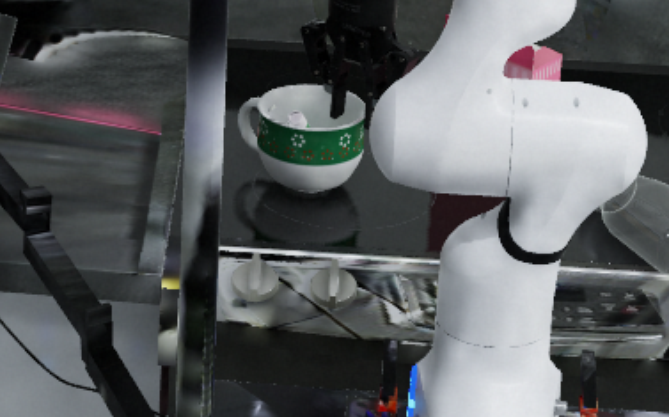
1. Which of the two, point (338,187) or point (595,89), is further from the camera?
point (338,187)
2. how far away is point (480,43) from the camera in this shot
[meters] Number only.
3.42
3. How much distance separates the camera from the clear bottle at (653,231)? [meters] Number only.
3.99
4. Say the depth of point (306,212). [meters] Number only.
4.10
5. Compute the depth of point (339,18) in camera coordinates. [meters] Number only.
4.02
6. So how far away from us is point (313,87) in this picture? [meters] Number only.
4.18
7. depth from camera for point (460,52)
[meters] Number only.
3.43
